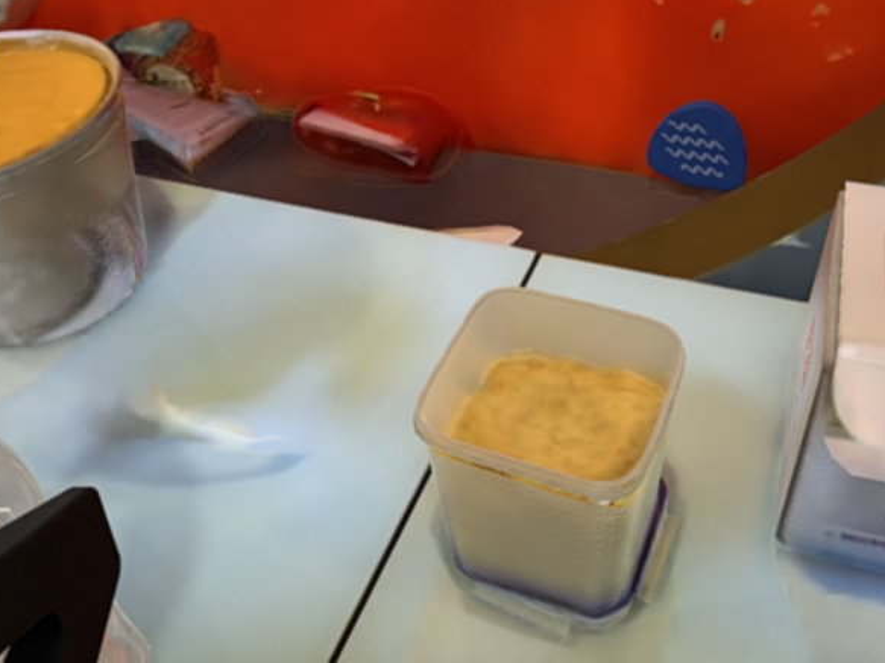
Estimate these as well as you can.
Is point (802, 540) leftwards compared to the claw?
No
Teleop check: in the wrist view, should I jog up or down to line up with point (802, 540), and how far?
Down by 263 millimetres
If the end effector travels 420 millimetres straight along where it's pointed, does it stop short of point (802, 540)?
No
